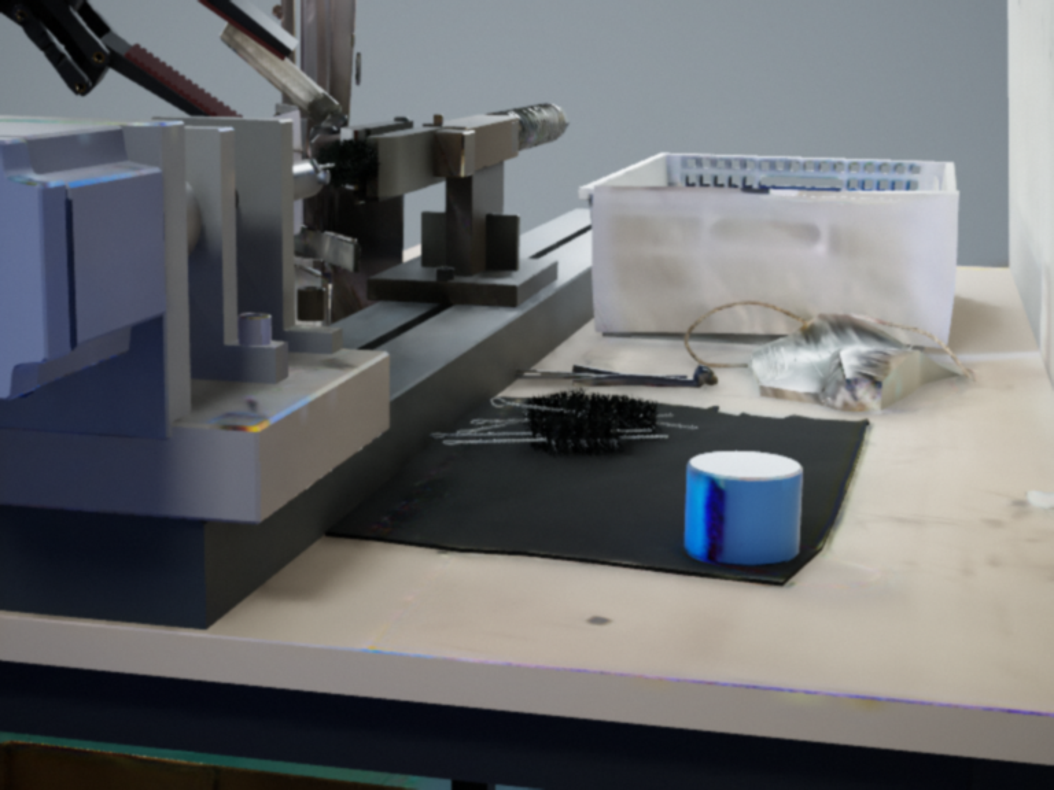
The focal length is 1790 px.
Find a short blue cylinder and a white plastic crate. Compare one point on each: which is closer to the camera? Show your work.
Short blue cylinder: pixel (759, 513), depth ≈ 74.4 cm
White plastic crate: pixel (644, 268), depth ≈ 127.3 cm
Comparison: 74.4 < 127.3
Answer: short blue cylinder
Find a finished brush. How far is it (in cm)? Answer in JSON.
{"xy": [590, 442], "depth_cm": 93.8}
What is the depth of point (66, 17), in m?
0.930
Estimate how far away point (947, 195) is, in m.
1.222
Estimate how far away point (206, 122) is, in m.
0.777
